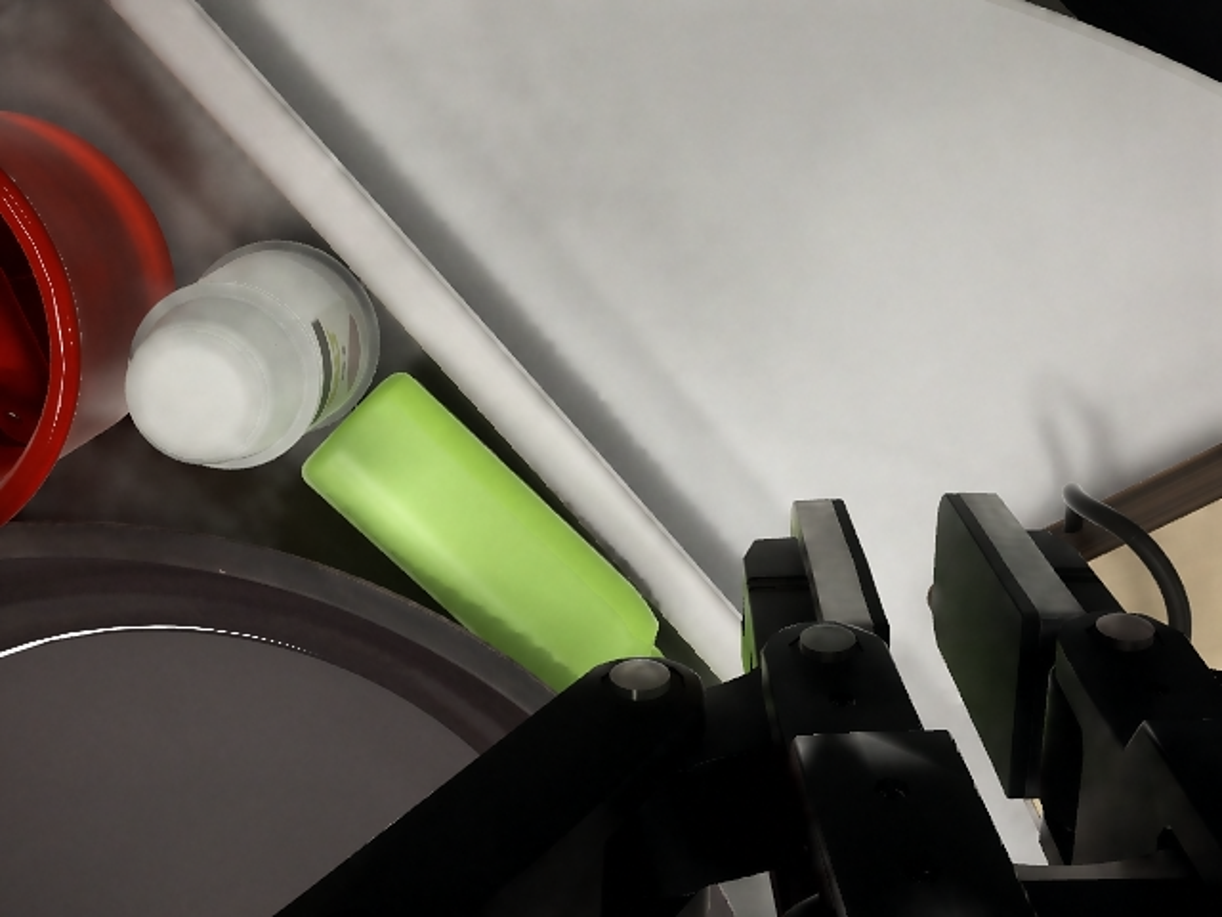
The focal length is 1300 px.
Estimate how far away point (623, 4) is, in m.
0.299
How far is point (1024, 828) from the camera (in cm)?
35.2
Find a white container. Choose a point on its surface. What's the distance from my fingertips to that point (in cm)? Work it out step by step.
Where the fingertips would meet: pixel (884, 569), depth ≈ 16.9 cm
White container: pixel (294, 306), depth ≈ 26.6 cm
Forward = object depth - fingertip depth = 26.6 - 16.9 = 9.7 cm
Right of the fingertips ≈ -10.0 cm
Down from the fingertips ≈ -4.6 cm
Distance = √(forward² + right² + down²) = √(9.7² + (-10.0)² + (-4.6)²) = 14.7 cm
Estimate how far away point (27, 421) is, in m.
0.296
